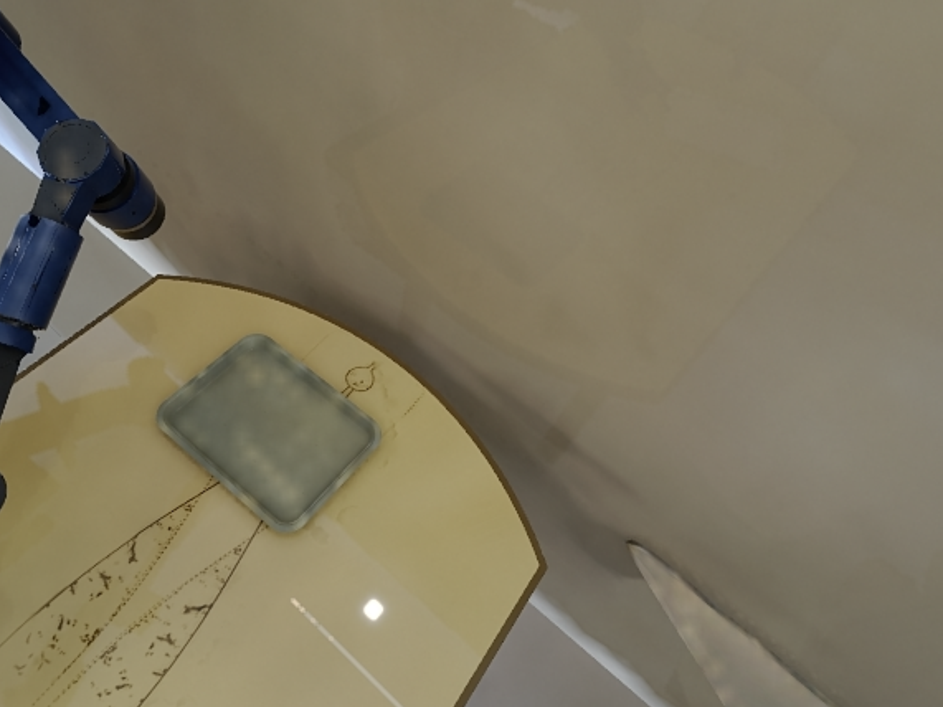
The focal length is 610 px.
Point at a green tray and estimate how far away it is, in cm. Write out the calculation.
Position in the image: (316, 430)
Endpoints: (219, 480), (315, 373)
Apparent size = sqrt((315 - 219)^2 + (480 - 373)^2) = 144 px
Physical size: about 22.9 cm
Distance = focal length * physical size / apparent size = 610 * 22.9 / 144 = 97.0 cm
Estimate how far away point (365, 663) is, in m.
0.820
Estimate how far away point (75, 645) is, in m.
0.789
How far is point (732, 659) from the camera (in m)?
1.104
